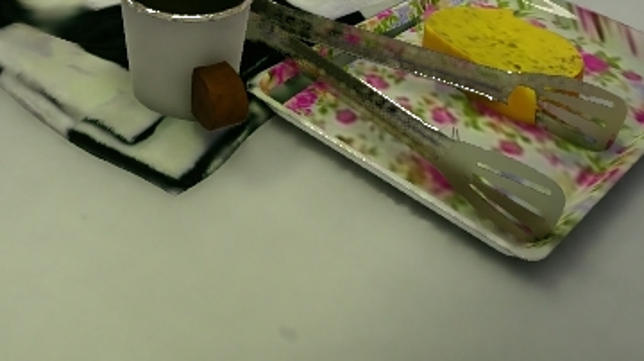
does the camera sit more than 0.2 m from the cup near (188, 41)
Yep.
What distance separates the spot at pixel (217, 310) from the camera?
~0.373 m.
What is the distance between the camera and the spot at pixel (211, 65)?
~0.433 m.
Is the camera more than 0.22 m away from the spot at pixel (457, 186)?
Yep.
